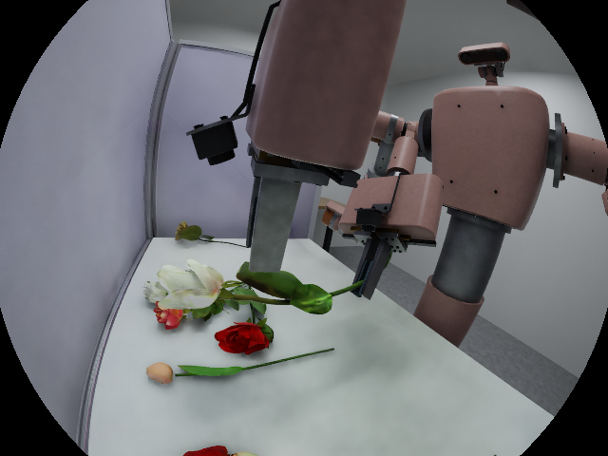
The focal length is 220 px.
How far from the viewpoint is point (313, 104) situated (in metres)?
0.057

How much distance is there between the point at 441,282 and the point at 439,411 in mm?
314

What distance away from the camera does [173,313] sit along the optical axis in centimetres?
28.2

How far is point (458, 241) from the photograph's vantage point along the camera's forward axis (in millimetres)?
405

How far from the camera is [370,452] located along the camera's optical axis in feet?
0.479

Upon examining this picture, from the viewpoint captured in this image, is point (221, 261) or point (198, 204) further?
point (198, 204)

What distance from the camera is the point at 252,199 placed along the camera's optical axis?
0.511 ft

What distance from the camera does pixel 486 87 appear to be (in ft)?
0.908

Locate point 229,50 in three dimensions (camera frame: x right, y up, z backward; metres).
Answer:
(-0.280, 0.665, -0.586)

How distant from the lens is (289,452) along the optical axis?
146mm

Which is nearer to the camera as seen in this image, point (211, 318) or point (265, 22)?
point (265, 22)

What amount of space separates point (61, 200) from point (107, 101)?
215 millimetres

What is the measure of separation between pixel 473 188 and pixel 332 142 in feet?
1.473

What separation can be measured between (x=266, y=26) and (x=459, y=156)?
469mm

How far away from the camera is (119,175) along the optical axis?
0.367 metres

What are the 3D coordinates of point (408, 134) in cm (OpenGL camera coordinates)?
(17.9, 16.1, -31.9)

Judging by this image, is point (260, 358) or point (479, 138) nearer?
point (260, 358)
